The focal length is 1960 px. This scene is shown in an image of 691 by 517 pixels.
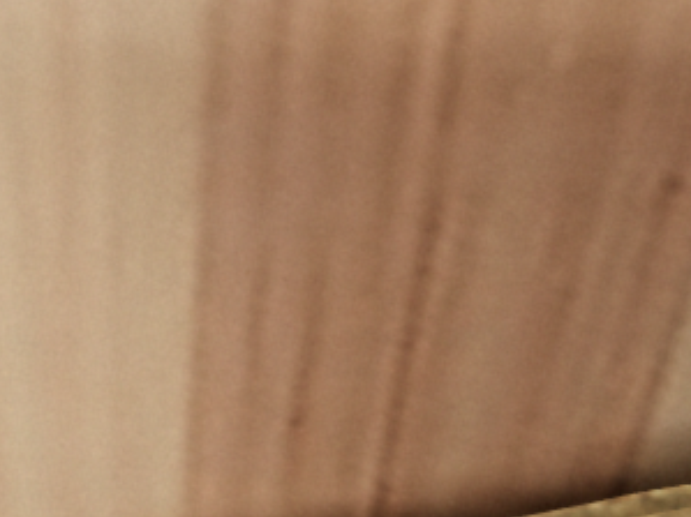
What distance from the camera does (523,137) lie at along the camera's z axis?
108 mm

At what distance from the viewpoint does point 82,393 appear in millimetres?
125

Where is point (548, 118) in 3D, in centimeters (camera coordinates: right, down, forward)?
(1.1, -0.8, 10.7)

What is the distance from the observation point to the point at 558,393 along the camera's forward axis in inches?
4.96

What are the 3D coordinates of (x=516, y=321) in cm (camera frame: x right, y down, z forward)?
(1.0, 0.4, 12.0)

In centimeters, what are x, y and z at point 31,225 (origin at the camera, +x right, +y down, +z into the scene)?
(-1.8, -0.2, 11.3)

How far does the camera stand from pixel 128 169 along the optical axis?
4.30 inches

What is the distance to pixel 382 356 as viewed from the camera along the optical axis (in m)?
0.123

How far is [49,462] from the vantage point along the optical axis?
13.1 centimetres

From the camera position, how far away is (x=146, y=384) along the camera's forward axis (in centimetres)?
12.5

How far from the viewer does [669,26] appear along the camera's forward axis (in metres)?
0.101

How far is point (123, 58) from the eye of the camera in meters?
0.103
